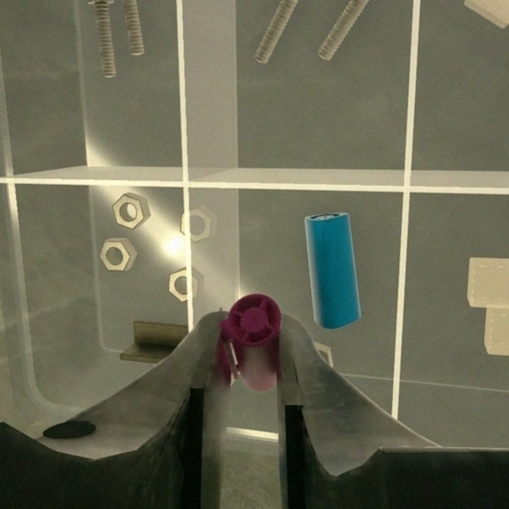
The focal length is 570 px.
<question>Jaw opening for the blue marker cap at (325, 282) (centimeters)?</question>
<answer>1.2 cm</answer>
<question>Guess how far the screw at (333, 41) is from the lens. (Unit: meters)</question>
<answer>0.145 m</answer>
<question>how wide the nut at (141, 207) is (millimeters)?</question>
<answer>11 mm</answer>
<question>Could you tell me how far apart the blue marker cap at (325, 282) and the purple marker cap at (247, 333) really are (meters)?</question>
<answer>0.037 m</answer>
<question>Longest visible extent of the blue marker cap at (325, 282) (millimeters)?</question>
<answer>31 mm</answer>
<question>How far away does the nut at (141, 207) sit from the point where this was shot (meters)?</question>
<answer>0.168 m</answer>
